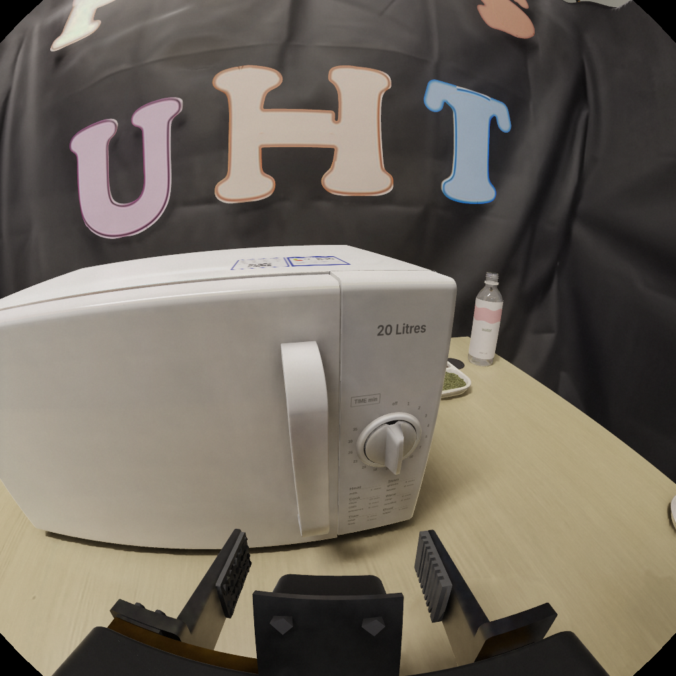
how far till the fingertips are even with the white microwave oven at pixel 339,395
Give it in centimeters. A rough figure will do. Number only.
Answer:
8
how far till the fingertips are even with the surface at 386,494
Give it in centimeters. A rough figure will do. Number only.
Answer:
12
how far till the fingertips are even with the surface at 255,350
Give it in centimeters. A rough figure will do. Number only.
Answer:
5
